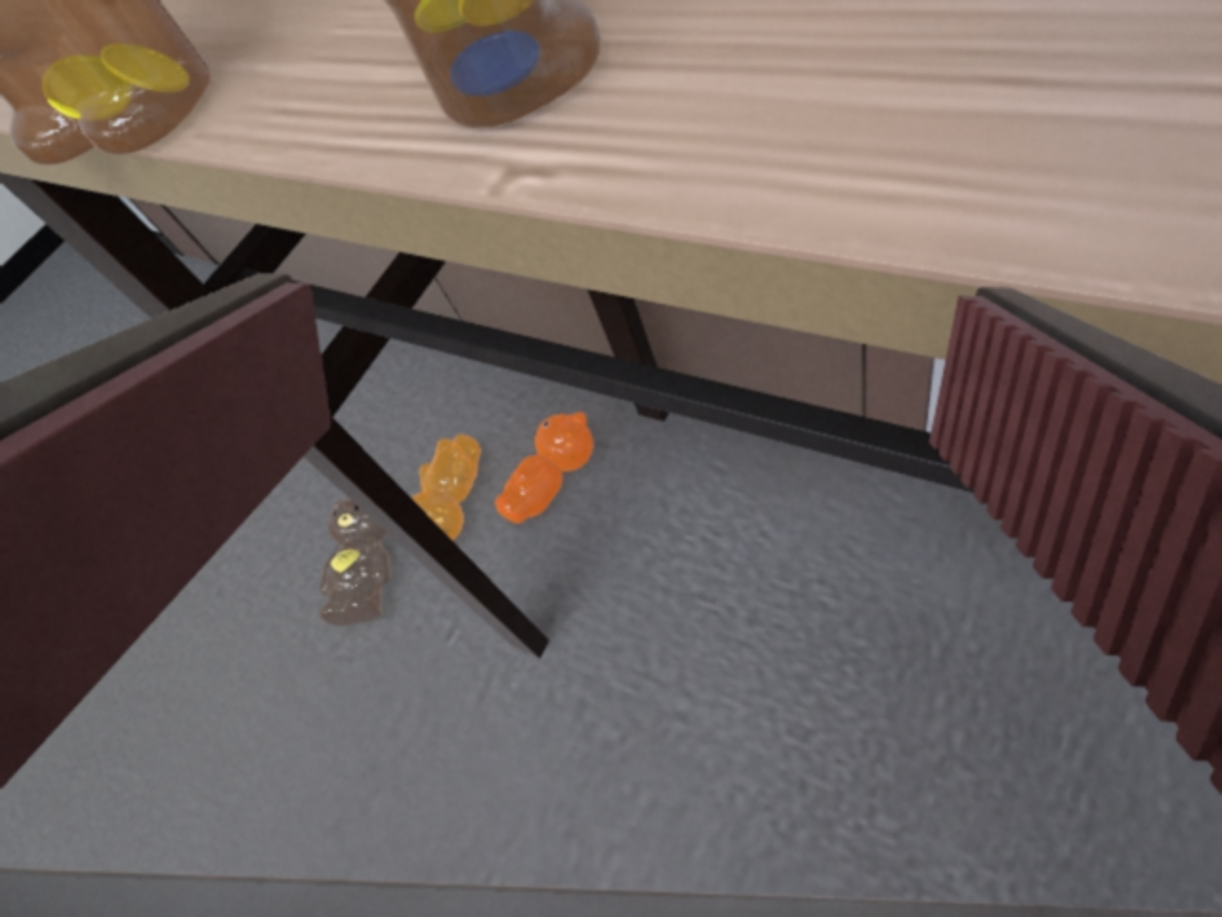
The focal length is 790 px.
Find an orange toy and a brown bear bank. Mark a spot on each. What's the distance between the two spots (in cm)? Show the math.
Orange toy: at (556, 446), depth ≈ 101.7 cm
Brown bear bank: at (344, 572), depth ≈ 100.7 cm
Offset across the image ≈ 31.4 cm
Depth offset = 101.7 − 100.7 = 1.0 cm
Straight-line distance = √(offset across the image² + depth offset²) = √(31.4² + 1.0²) = 31.4 cm
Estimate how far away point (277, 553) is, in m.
1.140
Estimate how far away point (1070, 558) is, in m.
0.077
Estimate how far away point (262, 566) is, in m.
1.134
